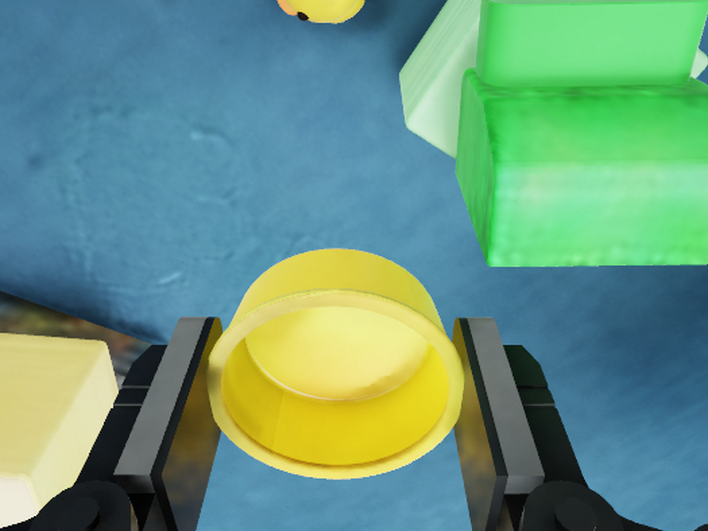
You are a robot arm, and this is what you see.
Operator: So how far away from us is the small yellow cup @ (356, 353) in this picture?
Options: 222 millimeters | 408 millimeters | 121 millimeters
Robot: 121 millimeters
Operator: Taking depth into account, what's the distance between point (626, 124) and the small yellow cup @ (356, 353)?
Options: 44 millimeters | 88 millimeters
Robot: 88 millimeters
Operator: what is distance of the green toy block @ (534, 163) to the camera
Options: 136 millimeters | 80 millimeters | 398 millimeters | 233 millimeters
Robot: 136 millimeters
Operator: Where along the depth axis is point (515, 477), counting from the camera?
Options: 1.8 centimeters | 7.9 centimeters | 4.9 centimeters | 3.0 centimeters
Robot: 7.9 centimeters
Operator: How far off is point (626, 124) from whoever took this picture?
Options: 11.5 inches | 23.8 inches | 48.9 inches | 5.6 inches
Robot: 5.6 inches
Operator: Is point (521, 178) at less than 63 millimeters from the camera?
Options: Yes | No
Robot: No
